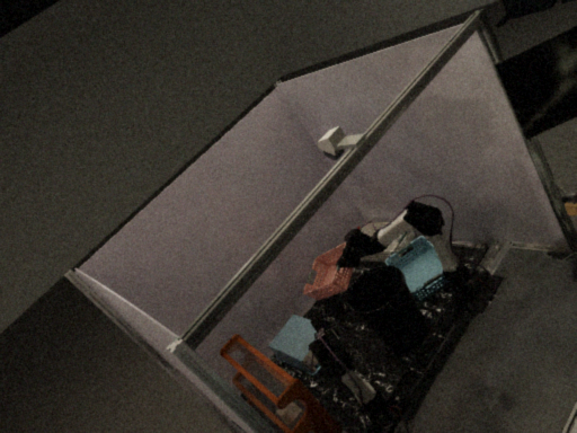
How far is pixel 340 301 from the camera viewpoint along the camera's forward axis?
2333 millimetres

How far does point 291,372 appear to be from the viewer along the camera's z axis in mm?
2150

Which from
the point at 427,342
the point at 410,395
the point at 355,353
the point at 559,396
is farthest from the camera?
the point at 355,353

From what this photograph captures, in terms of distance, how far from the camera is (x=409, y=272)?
2.210 metres

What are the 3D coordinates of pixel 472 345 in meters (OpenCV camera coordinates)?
(0.650, 0.456, 1.725)

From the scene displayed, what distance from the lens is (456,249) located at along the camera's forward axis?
214.9 centimetres

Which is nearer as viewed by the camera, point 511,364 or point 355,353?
point 511,364

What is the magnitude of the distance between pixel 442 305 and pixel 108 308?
132.1cm

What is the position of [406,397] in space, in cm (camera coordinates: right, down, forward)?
(41.5, 63.7, 172.0)

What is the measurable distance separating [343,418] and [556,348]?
76.7cm

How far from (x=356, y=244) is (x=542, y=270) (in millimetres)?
688

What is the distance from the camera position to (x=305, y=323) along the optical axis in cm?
221.9

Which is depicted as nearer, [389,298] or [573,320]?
[573,320]

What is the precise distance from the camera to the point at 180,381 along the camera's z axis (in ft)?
6.907

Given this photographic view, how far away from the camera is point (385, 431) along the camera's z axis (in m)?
1.648

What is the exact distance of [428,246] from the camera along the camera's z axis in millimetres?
2214

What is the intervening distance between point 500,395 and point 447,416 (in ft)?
0.588
